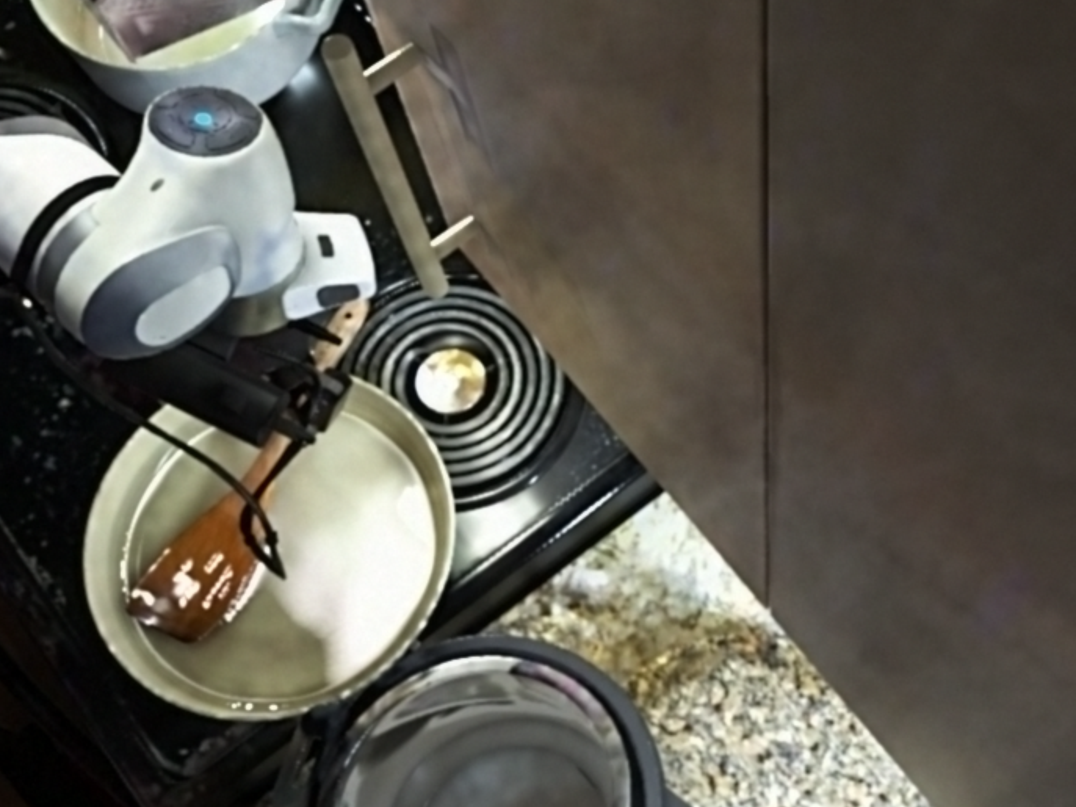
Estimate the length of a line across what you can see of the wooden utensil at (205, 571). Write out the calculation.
True size ≈ 7.3 cm
Edges: (170, 543), (238, 598)
Size in the image = sqrt((238 - 170)^2 + (598 - 543)^2) = 87 px
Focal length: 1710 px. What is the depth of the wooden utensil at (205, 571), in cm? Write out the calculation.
Depth = focal length * true size / size in the image = 1710 * 7.3 / 87 = 143.5 cm
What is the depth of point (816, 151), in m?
0.39
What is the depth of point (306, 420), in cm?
119.5
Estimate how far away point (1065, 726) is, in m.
0.52
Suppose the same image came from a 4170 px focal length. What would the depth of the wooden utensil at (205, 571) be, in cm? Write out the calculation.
Depth = focal length * true size / size in the image = 4170 * 7.3 / 87 = 349.9 cm
